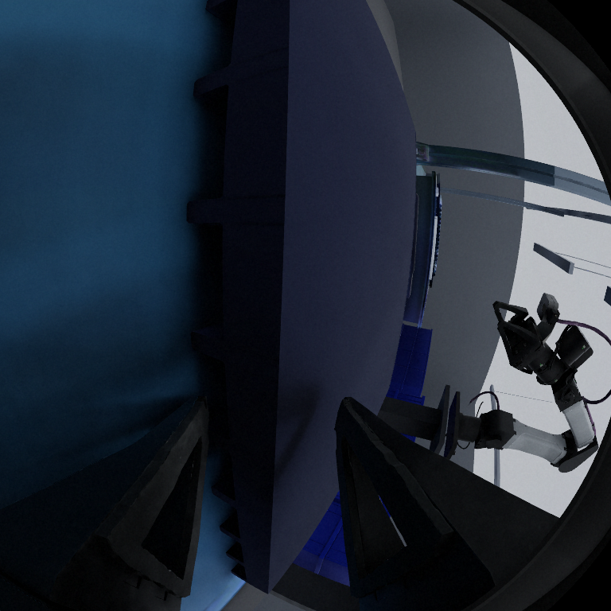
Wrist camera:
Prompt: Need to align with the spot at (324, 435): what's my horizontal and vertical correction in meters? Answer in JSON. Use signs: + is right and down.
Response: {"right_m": 0.025, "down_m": 0.034}

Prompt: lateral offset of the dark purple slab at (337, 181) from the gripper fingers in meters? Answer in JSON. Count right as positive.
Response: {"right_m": 0.021}

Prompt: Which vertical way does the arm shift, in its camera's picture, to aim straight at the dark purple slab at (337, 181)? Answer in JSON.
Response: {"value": "up"}

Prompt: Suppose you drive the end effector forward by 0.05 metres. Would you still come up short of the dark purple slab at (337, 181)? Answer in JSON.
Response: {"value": false}

